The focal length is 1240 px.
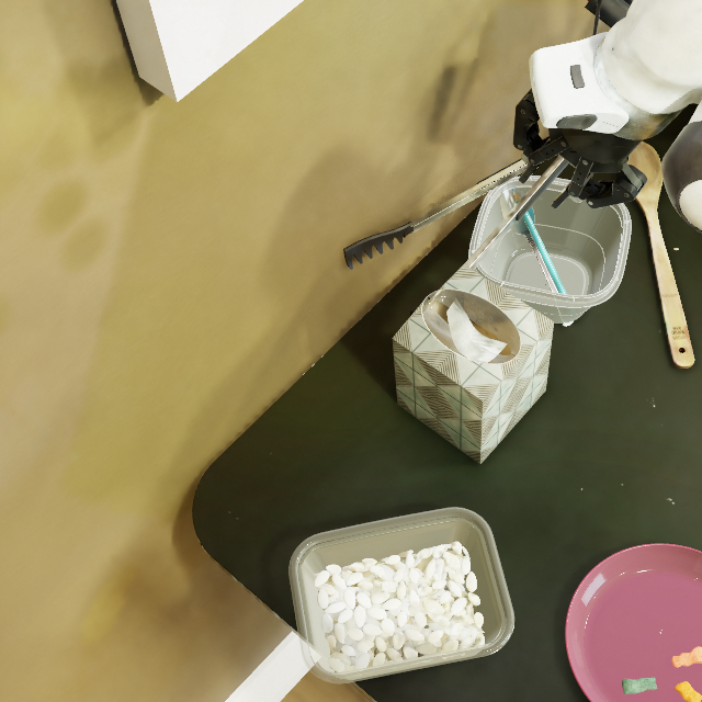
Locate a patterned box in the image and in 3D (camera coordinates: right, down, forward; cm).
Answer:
(443, 371), at (8.7, 1.9, 116.2)

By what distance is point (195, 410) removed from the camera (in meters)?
1.200

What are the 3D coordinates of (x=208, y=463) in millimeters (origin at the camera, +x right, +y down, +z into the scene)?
(-148, 117, 1286)

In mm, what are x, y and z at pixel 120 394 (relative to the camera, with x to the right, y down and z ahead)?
(-201, 38, 1079)

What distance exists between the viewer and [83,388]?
103.1 cm

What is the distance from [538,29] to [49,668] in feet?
2.745

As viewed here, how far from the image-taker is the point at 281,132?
1040 millimetres

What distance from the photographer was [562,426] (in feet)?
4.151

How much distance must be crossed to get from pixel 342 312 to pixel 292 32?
0.413m

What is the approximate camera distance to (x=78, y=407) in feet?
3.413

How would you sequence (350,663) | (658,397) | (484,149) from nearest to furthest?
(350,663)
(658,397)
(484,149)

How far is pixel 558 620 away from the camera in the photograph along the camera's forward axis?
1.158 meters

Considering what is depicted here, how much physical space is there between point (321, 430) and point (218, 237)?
0.299m

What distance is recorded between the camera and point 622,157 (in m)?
1.080

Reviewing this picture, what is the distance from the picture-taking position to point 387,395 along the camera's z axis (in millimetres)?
1299

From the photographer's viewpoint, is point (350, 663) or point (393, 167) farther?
point (393, 167)

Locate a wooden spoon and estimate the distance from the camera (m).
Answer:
(674,319), 1.315 m

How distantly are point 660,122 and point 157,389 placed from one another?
495 millimetres

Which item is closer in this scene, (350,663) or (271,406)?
(350,663)
